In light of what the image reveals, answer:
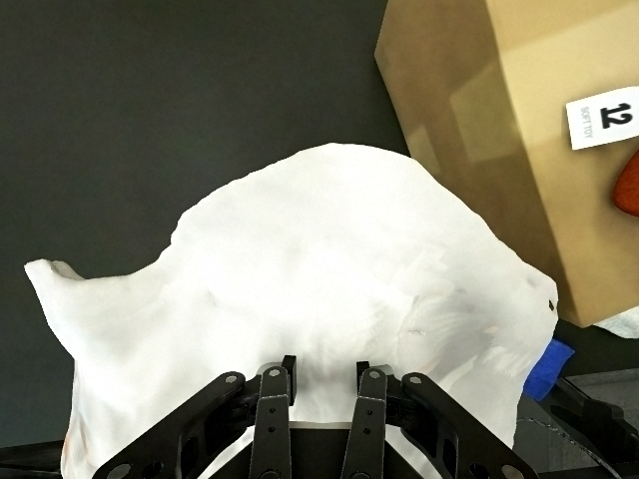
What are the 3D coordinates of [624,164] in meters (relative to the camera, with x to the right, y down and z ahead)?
(0.227, -0.056, 0.194)

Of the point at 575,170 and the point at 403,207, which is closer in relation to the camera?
the point at 403,207

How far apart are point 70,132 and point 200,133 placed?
0.209 metres

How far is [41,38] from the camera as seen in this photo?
0.466 m

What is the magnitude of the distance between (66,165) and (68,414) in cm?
45.5

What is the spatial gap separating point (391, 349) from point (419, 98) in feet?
1.017

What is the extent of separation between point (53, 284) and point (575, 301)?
33.9 centimetres

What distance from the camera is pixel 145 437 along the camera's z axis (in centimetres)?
10.3

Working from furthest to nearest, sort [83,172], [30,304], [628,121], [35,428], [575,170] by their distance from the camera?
[35,428] → [30,304] → [83,172] → [575,170] → [628,121]

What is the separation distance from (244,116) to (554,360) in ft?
2.184

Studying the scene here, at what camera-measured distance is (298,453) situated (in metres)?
0.095

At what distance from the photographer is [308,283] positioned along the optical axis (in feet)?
0.477

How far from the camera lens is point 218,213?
0.454 feet

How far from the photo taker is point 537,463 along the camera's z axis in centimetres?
101.6

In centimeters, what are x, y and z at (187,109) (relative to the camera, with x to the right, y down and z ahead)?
(-20.8, -20.8, 46.6)

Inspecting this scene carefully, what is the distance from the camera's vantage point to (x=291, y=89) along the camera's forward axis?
1.480 feet

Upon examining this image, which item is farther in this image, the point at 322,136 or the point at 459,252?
the point at 322,136

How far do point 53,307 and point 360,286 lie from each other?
0.508ft

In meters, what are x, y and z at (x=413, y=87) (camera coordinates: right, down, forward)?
(0.118, -0.188, 0.342)

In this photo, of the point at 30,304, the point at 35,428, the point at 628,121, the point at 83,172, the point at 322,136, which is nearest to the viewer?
the point at 628,121

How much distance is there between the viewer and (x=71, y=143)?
0.486 meters

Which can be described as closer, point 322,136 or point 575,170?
point 575,170

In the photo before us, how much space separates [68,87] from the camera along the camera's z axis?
0.473 m
